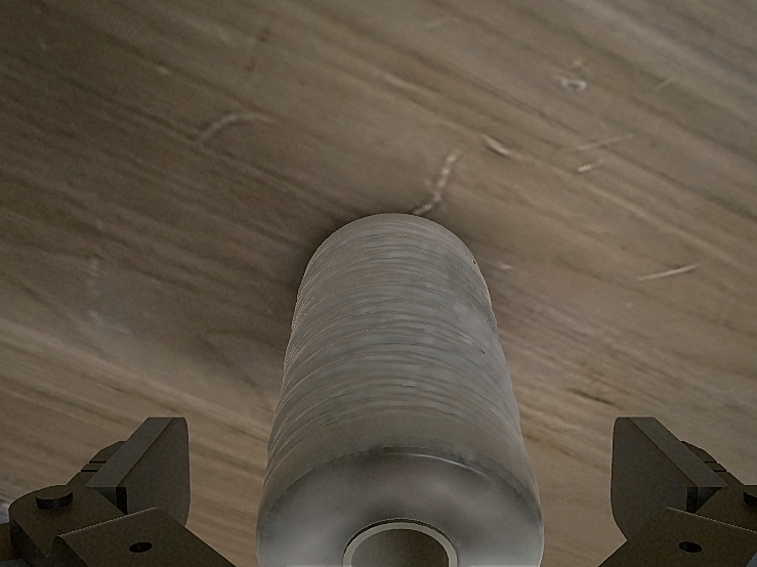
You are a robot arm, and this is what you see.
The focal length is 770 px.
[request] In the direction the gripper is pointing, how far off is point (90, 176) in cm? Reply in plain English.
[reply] The axial distance from the jaws to point (90, 176) is 5.4 cm.
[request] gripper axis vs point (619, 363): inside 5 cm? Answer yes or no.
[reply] No.
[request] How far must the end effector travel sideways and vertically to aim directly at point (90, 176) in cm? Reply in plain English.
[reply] Before approaching point (90, 176), the arm must first move 8.2 cm left and 5.7 cm up.
